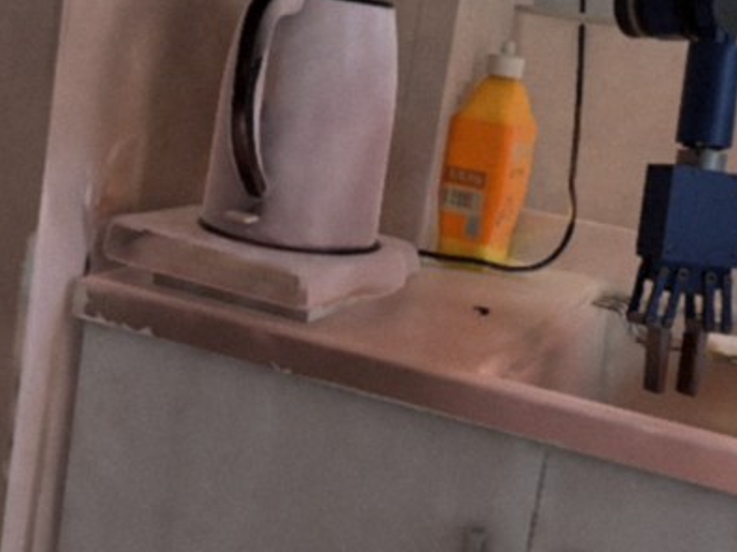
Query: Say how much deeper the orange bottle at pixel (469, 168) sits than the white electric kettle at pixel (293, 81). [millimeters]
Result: 321mm
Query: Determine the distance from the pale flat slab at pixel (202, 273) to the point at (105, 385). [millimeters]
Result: 139mm
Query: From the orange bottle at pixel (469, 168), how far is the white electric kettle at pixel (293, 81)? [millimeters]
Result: 367mm
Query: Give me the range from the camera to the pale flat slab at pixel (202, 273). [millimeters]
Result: 1035mm
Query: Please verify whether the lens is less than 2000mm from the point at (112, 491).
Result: yes
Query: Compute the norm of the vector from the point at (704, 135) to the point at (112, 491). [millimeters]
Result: 595mm
